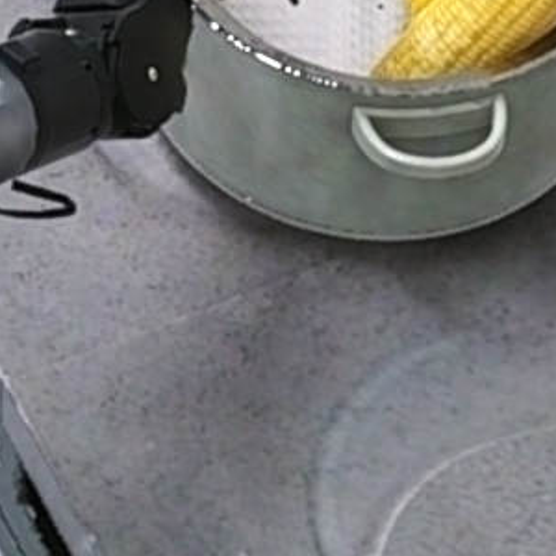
Q1. Estimate depth: the yellow corn at (493, 17). Use feet. Roughly is fine. Leave out the unit.
A1. 7

Q2. Camera distance of the spot at pixel (440, 362)? Use feet. Roughly is fine. Leave out the unit.
A2. 7

Q3. How far is the spot at pixel (319, 549) from where the picture was taken? Use feet. Roughly is fine. Leave out the unit.
A3. 7

Q4. What's the range from the camera to the spot at pixel (317, 171)? Use feet. Roughly is fine. Leave out the unit.
A4. 7

